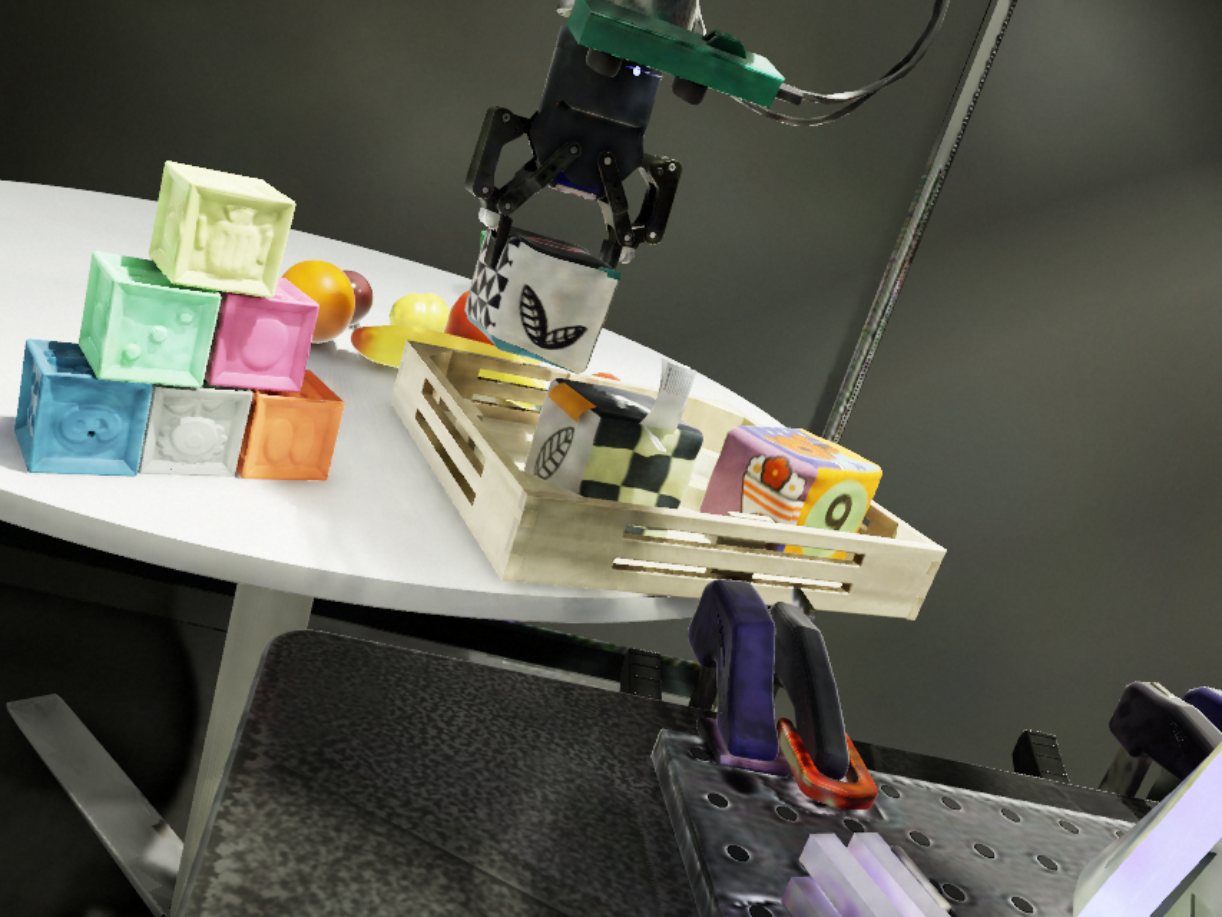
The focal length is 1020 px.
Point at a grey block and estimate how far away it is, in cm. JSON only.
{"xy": [179, 423], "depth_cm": 55.2}
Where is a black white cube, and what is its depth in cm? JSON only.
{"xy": [536, 272], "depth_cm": 69.2}
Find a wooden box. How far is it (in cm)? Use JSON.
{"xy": [539, 536], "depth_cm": 54.8}
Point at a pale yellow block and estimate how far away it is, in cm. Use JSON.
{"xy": [194, 217], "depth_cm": 50.4}
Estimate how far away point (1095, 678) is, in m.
1.93
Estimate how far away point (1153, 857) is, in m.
0.23
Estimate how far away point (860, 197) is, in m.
1.60
